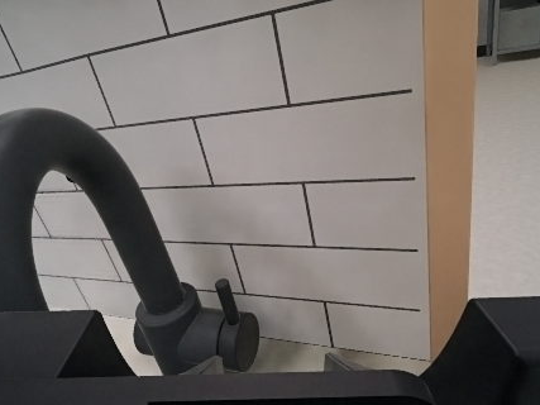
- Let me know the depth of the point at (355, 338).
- 22.6 centimetres from the camera.
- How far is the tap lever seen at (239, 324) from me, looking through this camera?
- It's about 20.7 centimetres away.
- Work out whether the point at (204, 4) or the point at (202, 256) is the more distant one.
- The more distant is the point at (202, 256).
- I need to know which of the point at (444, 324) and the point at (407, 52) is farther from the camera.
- The point at (407, 52) sits farther back.
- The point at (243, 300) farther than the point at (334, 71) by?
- The gap is 8.6 centimetres.
